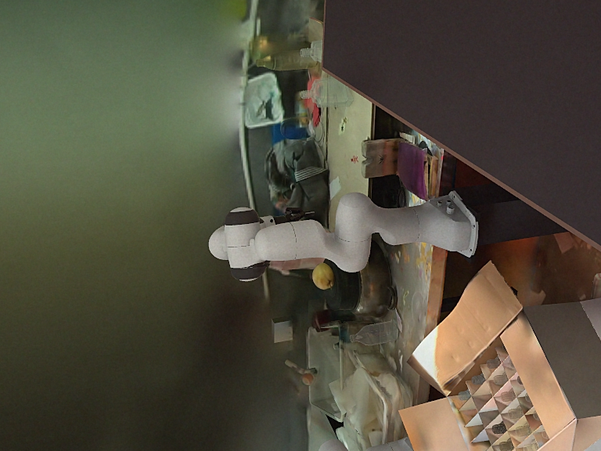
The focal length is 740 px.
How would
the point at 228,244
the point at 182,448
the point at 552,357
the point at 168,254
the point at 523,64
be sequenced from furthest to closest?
the point at 182,448
the point at 168,254
the point at 228,244
the point at 552,357
the point at 523,64

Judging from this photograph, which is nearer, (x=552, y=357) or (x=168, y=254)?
(x=552, y=357)

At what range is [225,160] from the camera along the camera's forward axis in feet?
9.967

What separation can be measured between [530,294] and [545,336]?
1016 mm

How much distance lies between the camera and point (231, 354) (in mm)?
3466

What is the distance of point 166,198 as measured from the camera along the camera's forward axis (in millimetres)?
3026

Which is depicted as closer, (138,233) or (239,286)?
(138,233)

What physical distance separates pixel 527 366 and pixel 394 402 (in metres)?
0.798

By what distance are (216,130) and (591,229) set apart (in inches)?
80.50

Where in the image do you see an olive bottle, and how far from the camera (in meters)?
(278, 64), 2.798 meters

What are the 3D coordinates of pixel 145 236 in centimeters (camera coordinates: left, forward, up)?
(64.6, 306.9, -4.7)

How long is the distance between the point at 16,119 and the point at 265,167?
995mm

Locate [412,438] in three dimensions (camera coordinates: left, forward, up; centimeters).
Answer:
(-36.5, 239.6, -69.0)

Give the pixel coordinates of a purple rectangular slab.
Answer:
(416, 158)

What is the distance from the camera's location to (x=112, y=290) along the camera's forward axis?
3.126 m

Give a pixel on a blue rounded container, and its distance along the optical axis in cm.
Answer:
(305, 131), 299.2 cm

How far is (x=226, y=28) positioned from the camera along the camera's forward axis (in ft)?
9.215

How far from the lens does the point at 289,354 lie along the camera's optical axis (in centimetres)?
357.9

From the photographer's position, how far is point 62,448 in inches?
133.38

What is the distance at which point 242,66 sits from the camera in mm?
2891
